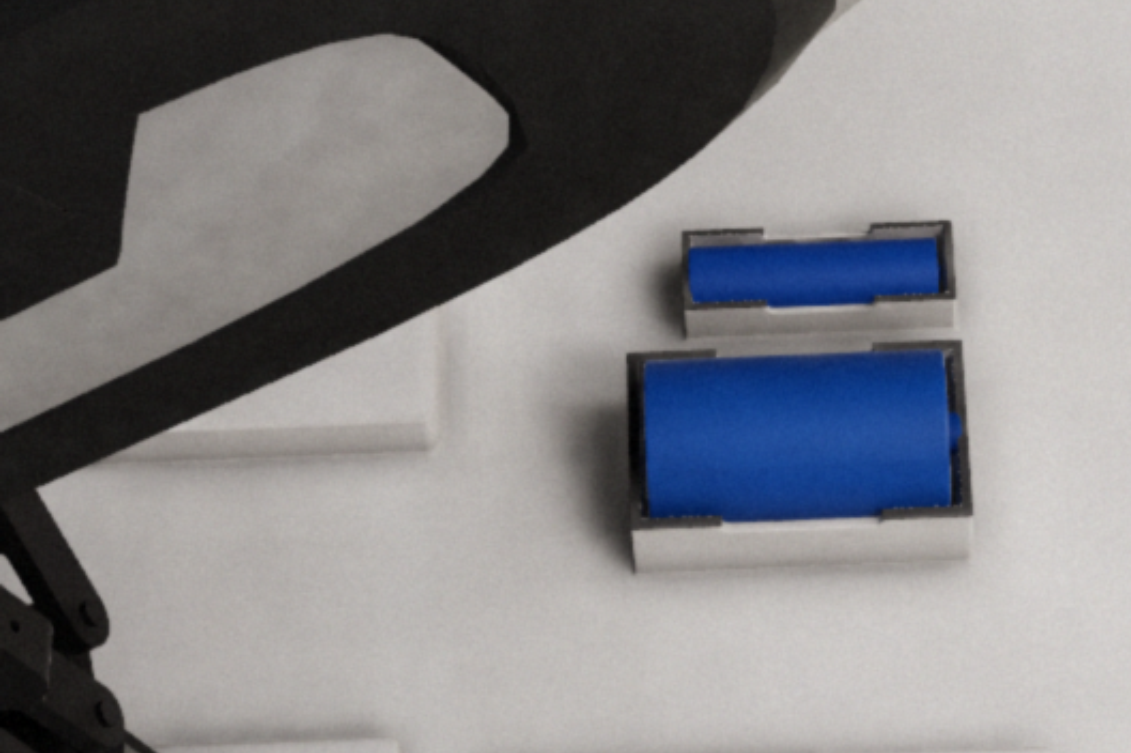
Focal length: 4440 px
Measured side to side, is the blue thin cylinder at x=839, y=285 larger than 2.6 cm?
=> no
How much jaw opening does the blue thick cylinder at x=700, y=456 require? Use centimeters.
=> 3.2 cm
how long is the blue thin cylinder at x=839, y=285 actually, not in the image
Use centimeters.
=> 5.0 cm
